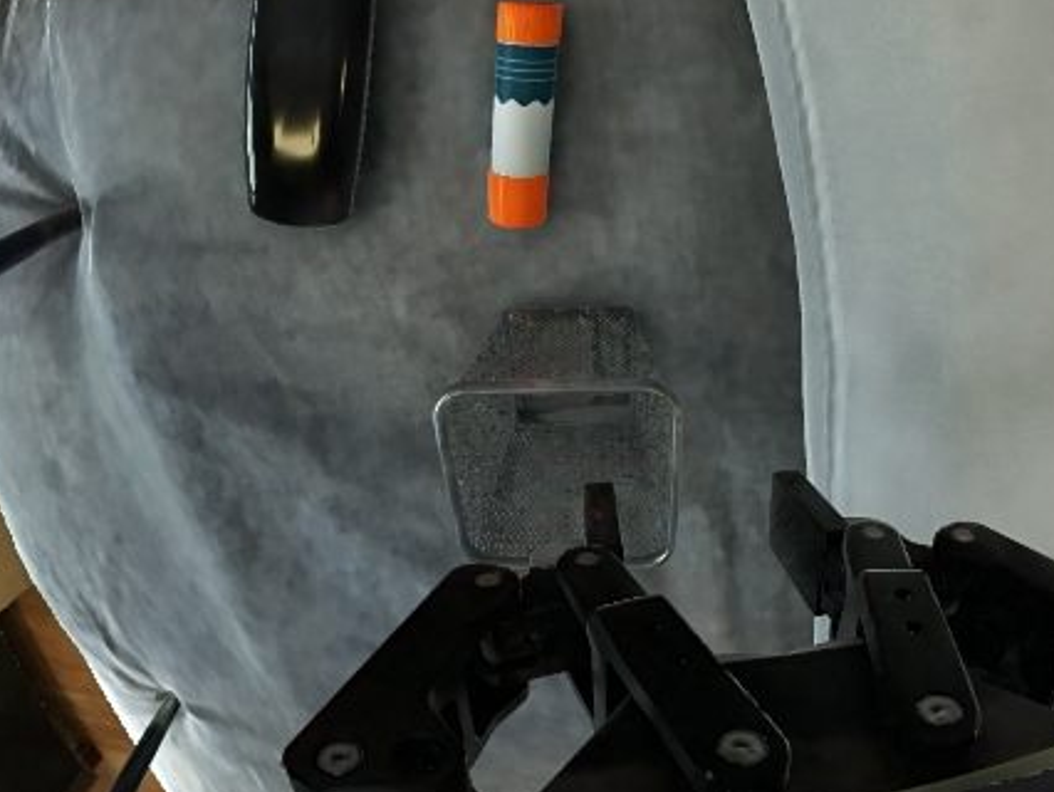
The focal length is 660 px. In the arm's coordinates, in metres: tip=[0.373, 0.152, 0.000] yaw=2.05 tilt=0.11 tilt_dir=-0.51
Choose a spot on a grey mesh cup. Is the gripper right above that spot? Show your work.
Grey mesh cup: pixel (570, 384)
Going straight down, the gripper lands at: (671, 405)
Error right in the image ≈ -0.038 m
Error up in the image ≈ 0.009 m
Image right, in the arm's axes = (cos(yaw), sin(yaw)) = (cos(2.05), sin(2.05)) = (-0.461, 0.887)
Image up, in the arm's axes = (-sin(yaw), cos(yaw)) = (-0.887, -0.461)
Move = error right × image right + error up × image up = -0.038 × (-0.461, 0.887) + 0.009 × (-0.887, -0.461) = (0.010, -0.038) m
Goal = tip + move = (0.373, 0.152) + (0.010, -0.038) = (0.383, 0.114) m
Length of the move = √(0.010² + (-0.038)²) = 0.039 m
Lined up (within 0.02 m)? 0.039 ≥ 0.02, so no
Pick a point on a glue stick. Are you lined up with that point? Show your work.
Glue stick: pixel (530, 60)
Going straight down, the gripper lands at: (671, 405)
Error right in the image ≈ -0.054 m
Error up in the image ≈ 0.137 m
Image right, in the arm's axes = (cos(yaw), sin(yaw)) = (cos(2.05), sin(2.05)) = (-0.461, 0.887)
Image up, in the arm's axes = (-sin(yaw), cos(yaw)) = (-0.887, -0.461)
Move = error right × image right + error up × image up = -0.054 × (-0.461, 0.887) + 0.137 × (-0.887, -0.461) = (-0.097, -0.111) m
Goal = tip + move = (0.373, 0.152) + (-0.097, -0.111) = (0.276, 0.041) m
Length of the move = √((-0.097)² + (-0.111)²) = 0.147 m
Lined up (within 0.02 m)? 0.147 ≥ 0.02, so no
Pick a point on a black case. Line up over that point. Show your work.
Black case: pixel (300, 129)
Going straight down, the gripper lands at: (671, 405)
Error right in the image ≈ -0.167 m
Error up in the image ≈ 0.119 m
Image right, in the arm's axes = (cos(yaw), sin(yaw)) = (cos(2.05), sin(2.05)) = (-0.461, 0.887)
Image up, in the arm's axes = (-sin(yaw), cos(yaw)) = (-0.887, -0.461)
Move = error right × image right + error up × image up = -0.167 × (-0.461, 0.887) + 0.119 × (-0.887, -0.461) = (-0.029, -0.203) m
Goal = tip + move = (0.373, 0.152) + (-0.029, -0.203) = (0.344, -0.051) m
Length of the move = √((-0.029)² + (-0.203)²) = 0.205 m
Lined up to begin with (within 0.02 m)? 0.205 ≥ 0.02, so no
